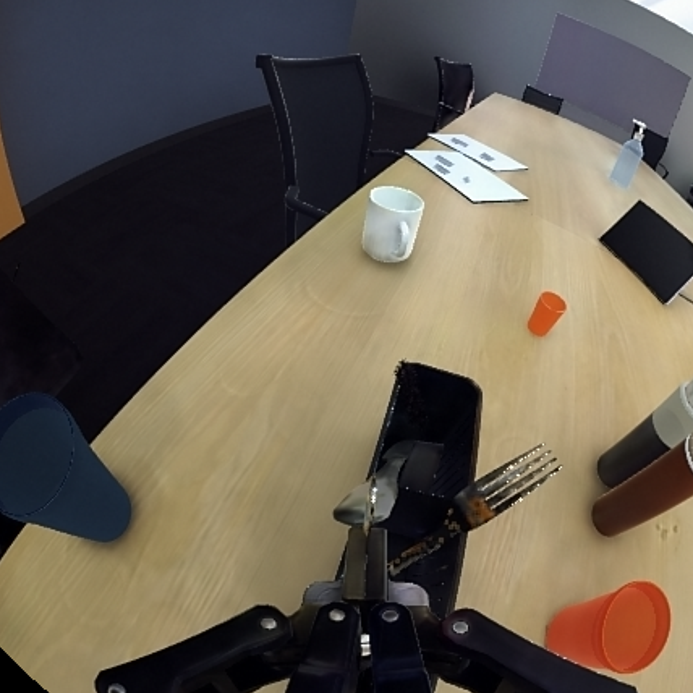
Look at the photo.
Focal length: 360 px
Range to the blue cup at [26, 454]?

0.187 m.

The white mug at [397, 225] is it farther from camera than the tablet at [659, 267]? Answer yes or no.

No.

Estimate the distance from the camera to the large orange cup at [601, 619].

0.150 m.

